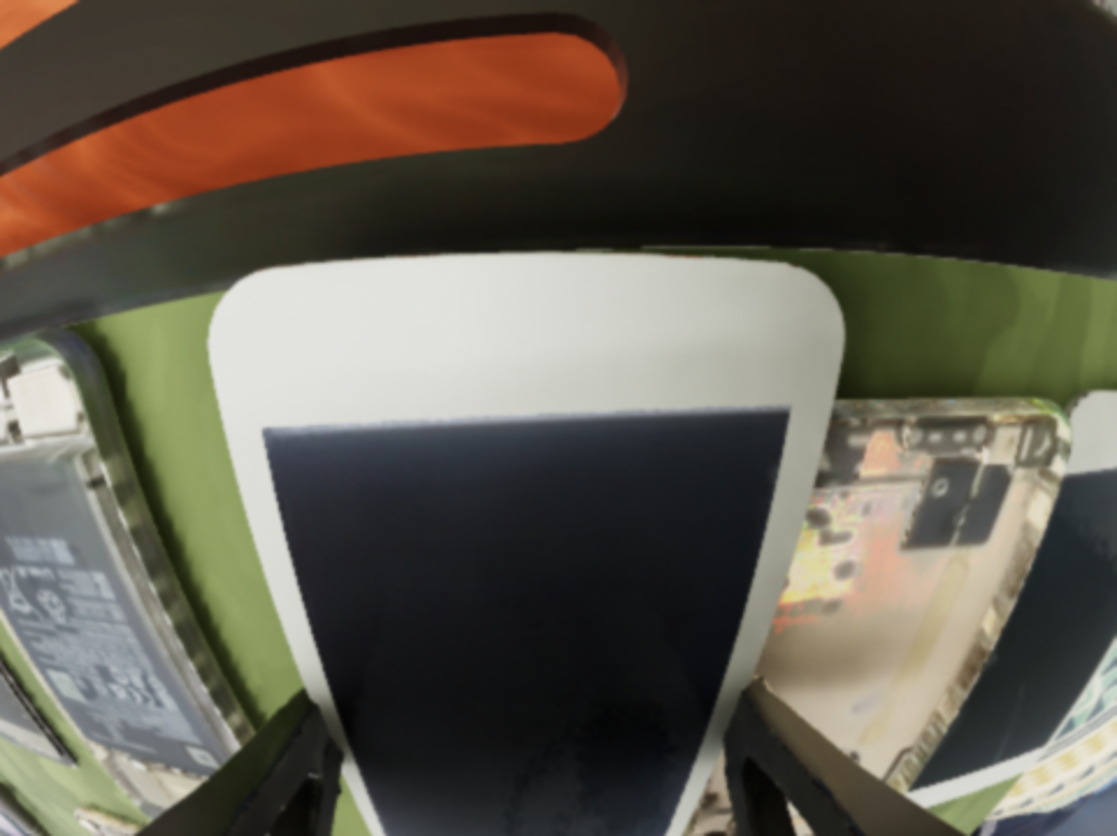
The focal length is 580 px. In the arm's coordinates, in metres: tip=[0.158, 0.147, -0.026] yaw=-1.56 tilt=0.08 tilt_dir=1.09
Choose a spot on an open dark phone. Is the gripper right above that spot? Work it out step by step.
Open dark phone: at (101, 665)
Spot straight below the gripper: (534, 661)
Offset right in the image ≈ -0.101 m
Offset up in the image ≈ -0.009 m
Image right, in the arm's axes = (cos(yaw), sin(yaw)) = (cos(-1.56), sin(-1.56)) = (0.011, -1.000)
Image up, in the arm's axes = (-sin(yaw), cos(yaw)) = (1.000, 0.011)
Move = offset right × image right + offset up × image up = -0.101 × (0.011, -1.000) + (-0.009) × (1.000, 0.011) = (-0.010, 0.101) m
New position = tip + move = (0.158, 0.147) + (-0.010, 0.101) = (0.148, 0.248) m
Distance to move = √((-0.010)² + 0.101²) = 0.101 m
Lined up (within 0.02 m)? 0.101 ≥ 0.02, so no
